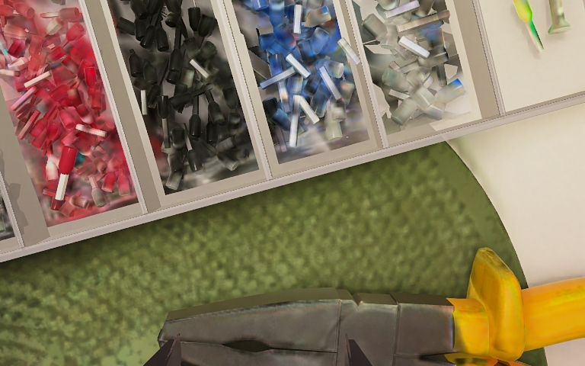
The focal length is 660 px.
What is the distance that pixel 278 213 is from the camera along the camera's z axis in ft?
0.68

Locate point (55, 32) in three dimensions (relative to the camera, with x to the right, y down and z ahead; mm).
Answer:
(-67, -43, 188)

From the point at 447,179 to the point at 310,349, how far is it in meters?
0.07

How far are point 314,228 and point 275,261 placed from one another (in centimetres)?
1.6

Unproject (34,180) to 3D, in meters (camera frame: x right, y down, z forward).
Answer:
(-0.075, -0.001, 0.194)

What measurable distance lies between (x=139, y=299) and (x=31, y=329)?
36 mm

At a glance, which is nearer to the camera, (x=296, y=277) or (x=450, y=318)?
(x=450, y=318)

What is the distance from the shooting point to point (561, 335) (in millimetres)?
187

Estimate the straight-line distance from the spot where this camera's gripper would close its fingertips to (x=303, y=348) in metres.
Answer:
0.05

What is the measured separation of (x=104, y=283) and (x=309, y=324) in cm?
6.9

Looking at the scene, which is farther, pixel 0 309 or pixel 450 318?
pixel 0 309

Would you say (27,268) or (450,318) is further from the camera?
(27,268)

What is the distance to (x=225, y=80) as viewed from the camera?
192 millimetres

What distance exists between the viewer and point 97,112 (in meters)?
0.19

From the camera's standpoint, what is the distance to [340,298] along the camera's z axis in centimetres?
18.4

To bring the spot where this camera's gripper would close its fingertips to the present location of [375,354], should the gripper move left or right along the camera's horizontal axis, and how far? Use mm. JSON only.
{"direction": "right", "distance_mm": 30}

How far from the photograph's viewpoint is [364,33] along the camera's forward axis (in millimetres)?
199

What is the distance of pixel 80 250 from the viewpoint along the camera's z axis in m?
0.21

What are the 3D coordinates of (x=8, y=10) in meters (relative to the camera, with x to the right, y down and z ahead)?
(-0.080, -0.049, 0.187)

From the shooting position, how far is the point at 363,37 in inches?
7.85

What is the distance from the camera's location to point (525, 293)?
0.634 ft

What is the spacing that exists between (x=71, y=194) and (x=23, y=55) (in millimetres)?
42

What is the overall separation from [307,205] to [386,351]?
1.97 inches

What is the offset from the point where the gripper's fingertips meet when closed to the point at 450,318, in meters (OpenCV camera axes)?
(0.051, 0.005, 0.050)
